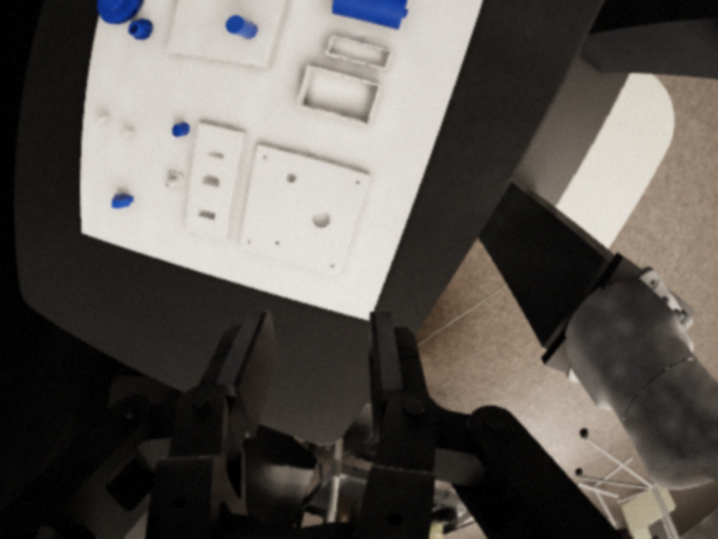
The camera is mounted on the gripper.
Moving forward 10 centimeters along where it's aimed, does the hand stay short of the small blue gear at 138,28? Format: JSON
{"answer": true}
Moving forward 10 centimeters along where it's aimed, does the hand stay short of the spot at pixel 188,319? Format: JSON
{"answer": true}
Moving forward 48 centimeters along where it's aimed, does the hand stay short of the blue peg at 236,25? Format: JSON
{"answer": false}
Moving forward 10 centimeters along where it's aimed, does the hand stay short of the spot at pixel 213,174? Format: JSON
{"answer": true}
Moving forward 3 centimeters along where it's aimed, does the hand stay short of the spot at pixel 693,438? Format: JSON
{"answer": false}
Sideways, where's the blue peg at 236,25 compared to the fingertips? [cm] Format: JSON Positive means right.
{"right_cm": -8.5}
